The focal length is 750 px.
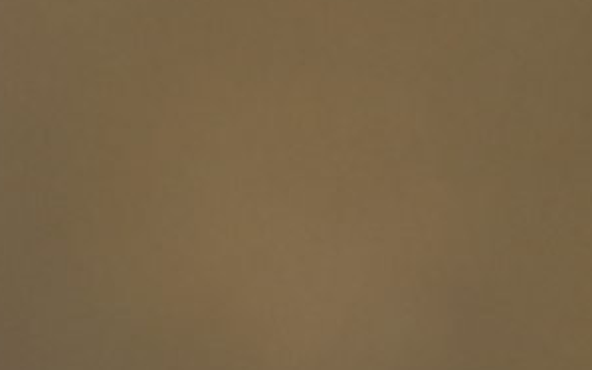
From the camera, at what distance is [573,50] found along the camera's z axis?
0.739 feet

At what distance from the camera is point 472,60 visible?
211 mm

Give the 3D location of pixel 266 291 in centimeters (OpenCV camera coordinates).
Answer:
(-0.8, 2.8, 19.7)

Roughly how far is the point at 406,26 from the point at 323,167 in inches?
1.64

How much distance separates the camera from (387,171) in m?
0.206

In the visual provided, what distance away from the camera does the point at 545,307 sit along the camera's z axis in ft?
0.797

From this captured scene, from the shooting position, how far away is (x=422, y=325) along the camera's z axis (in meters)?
0.223

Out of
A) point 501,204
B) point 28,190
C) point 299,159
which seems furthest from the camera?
point 501,204

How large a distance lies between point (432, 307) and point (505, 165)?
0.151 ft

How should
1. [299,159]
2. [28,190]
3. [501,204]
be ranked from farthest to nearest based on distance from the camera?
[501,204] > [299,159] > [28,190]

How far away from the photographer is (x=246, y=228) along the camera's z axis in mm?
191

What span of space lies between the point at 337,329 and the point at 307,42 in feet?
0.258

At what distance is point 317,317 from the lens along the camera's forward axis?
0.677 ft

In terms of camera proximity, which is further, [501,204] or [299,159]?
[501,204]

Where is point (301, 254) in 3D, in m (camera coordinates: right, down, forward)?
(0.001, 0.018, 0.200)

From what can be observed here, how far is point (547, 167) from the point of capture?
23.1cm

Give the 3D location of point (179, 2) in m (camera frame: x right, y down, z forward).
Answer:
(-0.027, -0.041, 0.172)

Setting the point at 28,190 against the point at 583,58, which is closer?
the point at 28,190

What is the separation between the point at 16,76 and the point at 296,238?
8.1 centimetres

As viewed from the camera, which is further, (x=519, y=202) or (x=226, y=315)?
(x=519, y=202)

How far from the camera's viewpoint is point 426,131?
20.9cm

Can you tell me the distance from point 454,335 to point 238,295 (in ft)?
0.240

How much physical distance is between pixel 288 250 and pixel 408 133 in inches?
1.79
